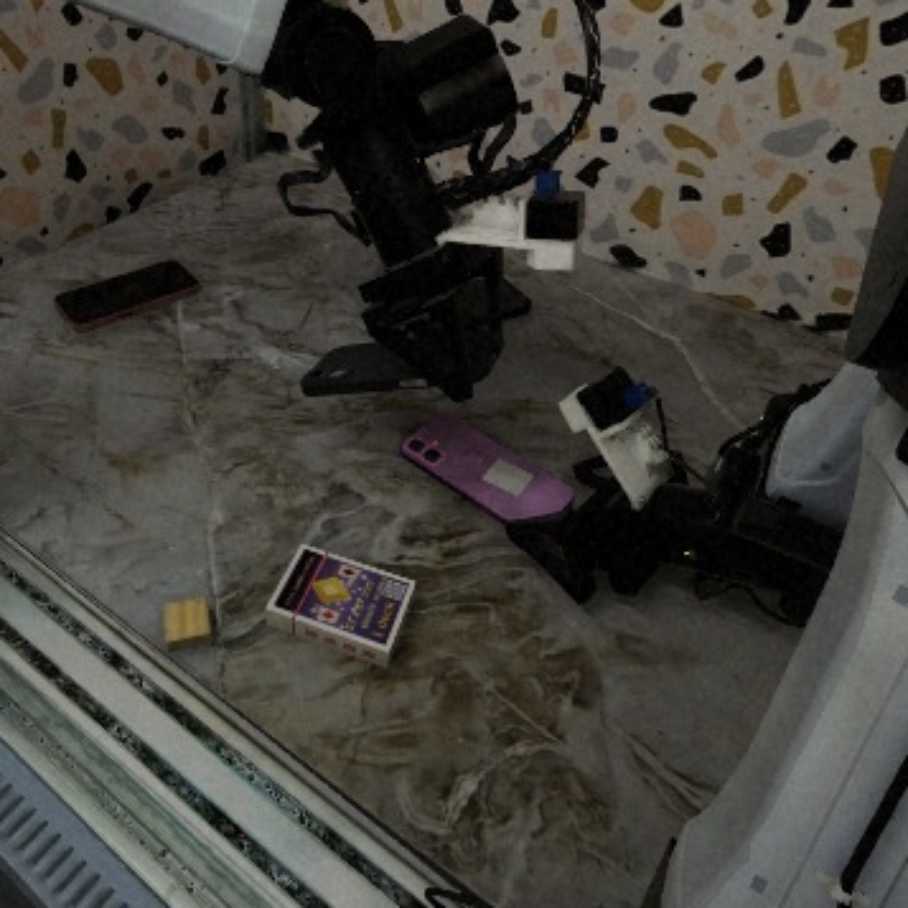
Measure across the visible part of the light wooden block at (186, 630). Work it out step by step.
Real size ≈ 3.2 cm
Edge pixels: (183, 600), (189, 648)
Size in pixels = √((189 − 183)² + (648 − 600)²) = 48 px
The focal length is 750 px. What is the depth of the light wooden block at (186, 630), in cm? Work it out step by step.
Depth = focal length × real size ÷ size in pixels = 750 × 3.2 ÷ 48 = 50.0 cm
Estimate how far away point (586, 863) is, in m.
0.418
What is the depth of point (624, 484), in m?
0.516
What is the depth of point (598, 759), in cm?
46.3
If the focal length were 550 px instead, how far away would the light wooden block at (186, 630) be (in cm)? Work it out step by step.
Depth = focal length × real size ÷ size in pixels = 550 × 3.2 ÷ 48 = 36.7 cm
